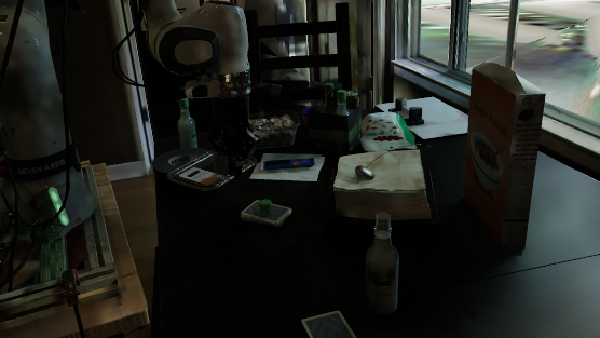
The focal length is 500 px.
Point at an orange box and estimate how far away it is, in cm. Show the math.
Position in the image: (504, 131)
Edges: (496, 244), (509, 69)
Size in the image = sqrt((509 - 496)^2 + (244 - 69)^2) = 175 px
True size ≈ 31.3 cm
Distance from the camera = focal length * true size / size in the image = 500 * 31.3 / 175 = 89.4 cm
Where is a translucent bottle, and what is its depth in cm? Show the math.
Position in the image: (381, 289)
Edges: (366, 264), (399, 264)
Size in the image = 399 - 366 = 33 px
True size ≈ 4.7 cm
Distance from the camera = focal length * true size / size in the image = 500 * 4.7 / 33 = 71.2 cm
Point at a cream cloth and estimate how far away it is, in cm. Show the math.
Position in the image: (387, 173)
Edges: (338, 170), (422, 170)
Size in the image = 422 - 338 = 84 px
True size ≈ 16.5 cm
Distance from the camera = focal length * true size / size in the image = 500 * 16.5 / 84 = 98.2 cm
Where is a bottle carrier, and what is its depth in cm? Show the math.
Position in the image: (330, 134)
Edges: (334, 87), (334, 153)
Size in the image = 153 - 87 = 66 px
True size ≈ 17.4 cm
Distance from the camera = focal length * true size / size in the image = 500 * 17.4 / 66 = 131.8 cm
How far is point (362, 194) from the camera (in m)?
0.95
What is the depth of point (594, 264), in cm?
83.5
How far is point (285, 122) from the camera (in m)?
1.45
